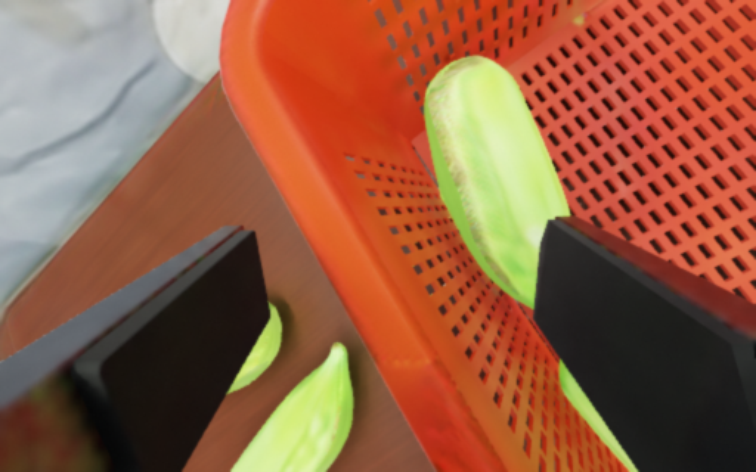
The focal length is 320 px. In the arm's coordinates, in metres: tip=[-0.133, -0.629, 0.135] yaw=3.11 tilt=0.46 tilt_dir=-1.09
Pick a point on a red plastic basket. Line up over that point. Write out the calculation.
Red plastic basket: at (338, 77)
Where the gripper would land: (422, 262)
Gap right in the picture ≈ -0.033 m
Gap up in the picture ≈ 0.075 m
Picture right, in the arm's axes = (cos(yaw), sin(yaw)) = (cos(3.11), sin(3.11)) = (-1.000, 0.032)
Picture up, in the arm's axes = (-sin(yaw), cos(yaw)) = (-0.032, -1.000)
Move = gap right × picture right + gap up × picture up = -0.033 × (-1.000, 0.032) + 0.075 × (-0.032, -1.000) = (0.031, -0.076) m
Goal = tip + move = (-0.133, -0.629) + (0.031, -0.076) = (-0.102, -0.705) m
Distance to move = √(0.031² + (-0.076)²) = 0.082 m
Lined up already (within 0.02 m)? 0.082 ≥ 0.02, so no
